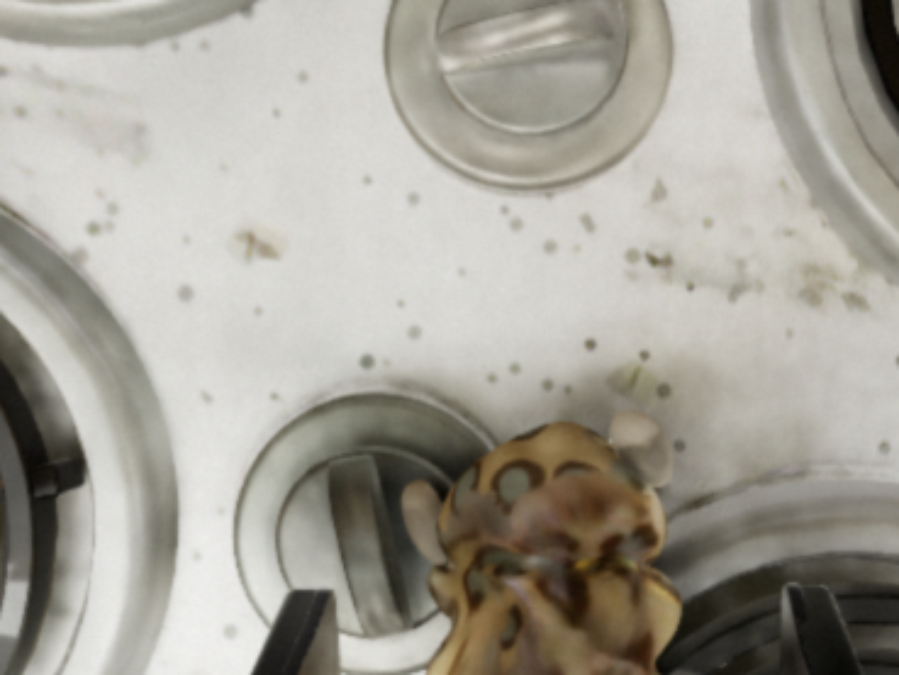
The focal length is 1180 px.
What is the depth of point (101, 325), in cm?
21.9
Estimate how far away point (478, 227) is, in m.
0.223
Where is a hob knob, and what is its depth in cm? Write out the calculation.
Pixel: (493, 40)
Edges: (434, 42), (628, 42)
Size in the image = 628 - 434 = 194 px
Physical size: about 3.4 cm
Depth = focal length * physical size / size in the image = 1180 * 3.4 / 194 = 20.7 cm
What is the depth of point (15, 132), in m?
0.224
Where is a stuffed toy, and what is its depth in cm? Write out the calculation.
Pixel: (571, 515)
Edges: (448, 632), (679, 598)
Size in the image = sqrt((679 - 448)^2 + (632 - 598)^2) = 233 px
Physical size: about 3.9 cm
Depth = focal length * physical size / size in the image = 1180 * 3.9 / 233 = 19.8 cm
